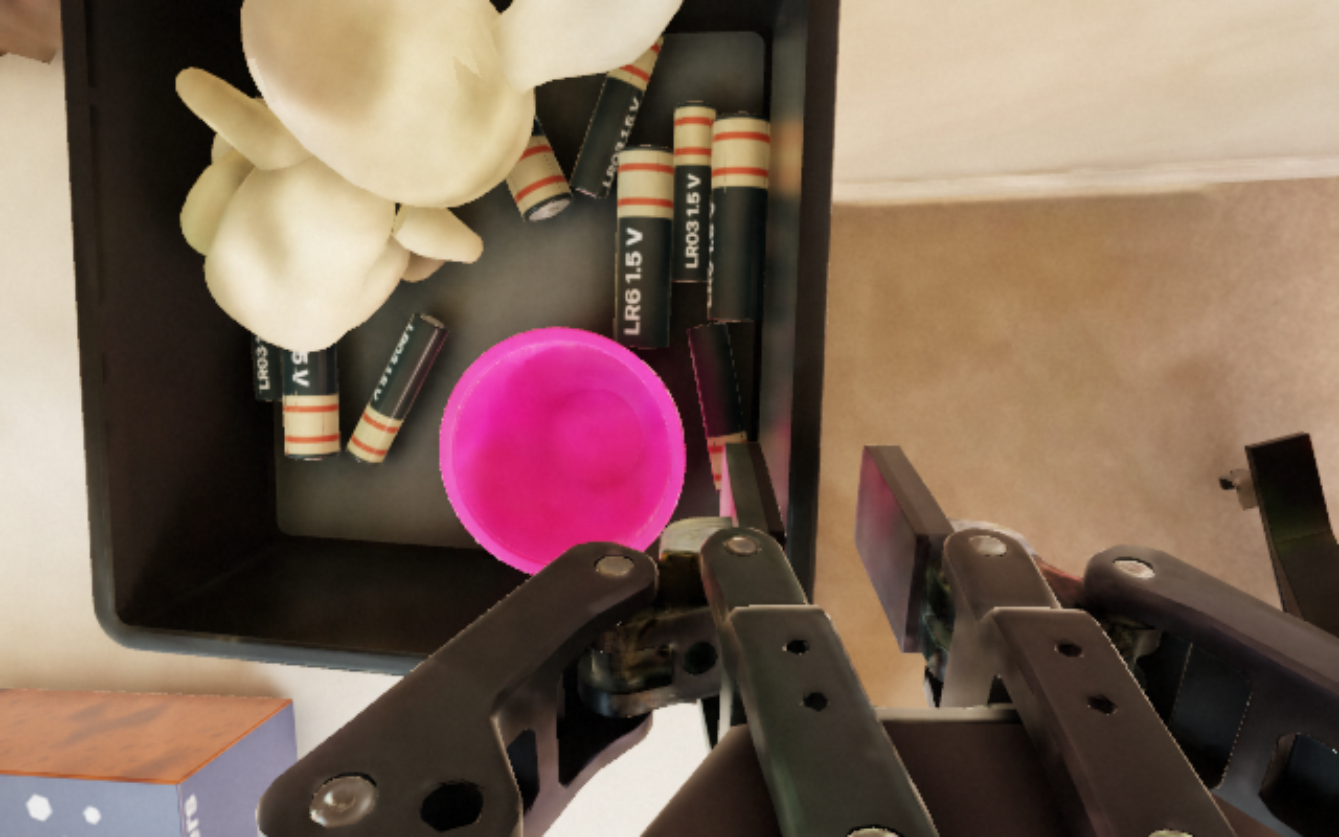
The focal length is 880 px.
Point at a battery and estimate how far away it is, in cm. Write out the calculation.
Pixel: (731, 155)
Edge pixels: (735, 319), (741, 113)
Size in the image = sqrt((741 - 735)^2 + (319 - 113)^2) = 206 px
Physical size ≈ 4.9 cm
Distance from the camera = focal length * physical size / size in the image = 880 * 4.9 / 206 = 20.9 cm
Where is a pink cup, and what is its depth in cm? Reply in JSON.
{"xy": [553, 442], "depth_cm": 23.6}
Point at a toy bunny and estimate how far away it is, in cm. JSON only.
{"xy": [394, 65], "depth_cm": 16.4}
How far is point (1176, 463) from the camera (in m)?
1.223
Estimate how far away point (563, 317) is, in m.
0.234
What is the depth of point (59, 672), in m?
0.276
